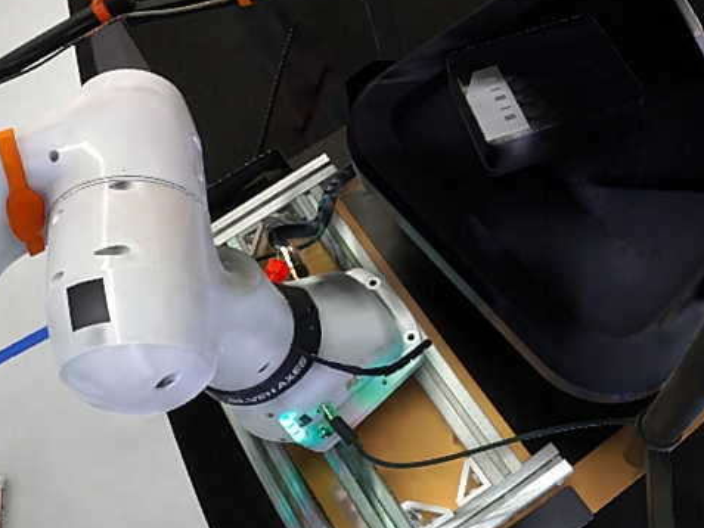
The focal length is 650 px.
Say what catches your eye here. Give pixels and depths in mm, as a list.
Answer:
- small black box (524, 103): 533 mm

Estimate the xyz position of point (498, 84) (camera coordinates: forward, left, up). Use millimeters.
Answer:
(547, -130, 158)

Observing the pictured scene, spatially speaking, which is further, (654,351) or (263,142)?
(263,142)

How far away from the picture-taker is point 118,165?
37.2cm

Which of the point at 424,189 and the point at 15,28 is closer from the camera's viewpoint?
the point at 424,189

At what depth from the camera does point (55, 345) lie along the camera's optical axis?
340 mm

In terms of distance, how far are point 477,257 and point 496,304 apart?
4.3 centimetres

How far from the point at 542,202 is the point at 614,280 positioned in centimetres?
9.6

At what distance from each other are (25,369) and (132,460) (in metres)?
0.246

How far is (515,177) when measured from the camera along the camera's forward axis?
22.31 inches

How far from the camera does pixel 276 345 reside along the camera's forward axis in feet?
1.760

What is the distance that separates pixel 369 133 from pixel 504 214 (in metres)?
0.146

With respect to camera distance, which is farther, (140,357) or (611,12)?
(611,12)

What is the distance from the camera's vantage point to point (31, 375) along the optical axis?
0.879 meters

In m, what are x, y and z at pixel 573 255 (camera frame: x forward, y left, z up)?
(0.525, -0.187, 0.004)

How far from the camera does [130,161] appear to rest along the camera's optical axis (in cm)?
37.6

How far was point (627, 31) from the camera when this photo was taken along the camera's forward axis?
0.610 m

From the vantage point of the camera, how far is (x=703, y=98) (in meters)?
0.559
